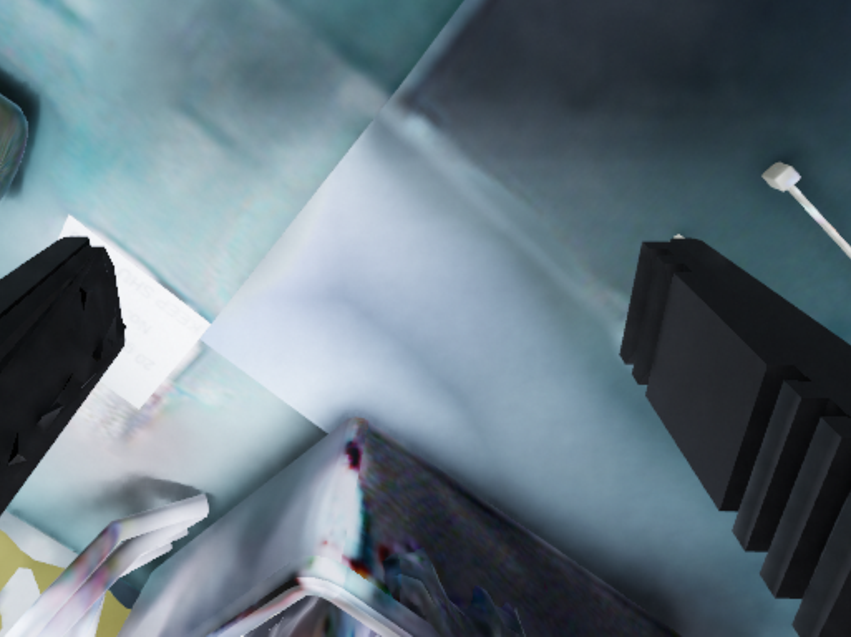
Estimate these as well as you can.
end effector lateral offset to the bent white rods at column 78, row 598: left by 94 mm
L/R of the rectangular bin at column 312, row 500 w.r.t. gripper: left
fingers to the white cable tie at column 773, row 178 forward along the gripper's pointing direction: 62 mm
the rectangular bin at column 312, row 500 distance to camera: 156 mm
required TCP move to reach the spot at column 850, row 5: right by 95 mm / up by 32 mm / forward by 65 mm
the white cable tie at column 773, row 178 sideways correction: right by 88 mm
Image-frame vertical shift to point the jaws at the bent white rods at column 78, row 598: down
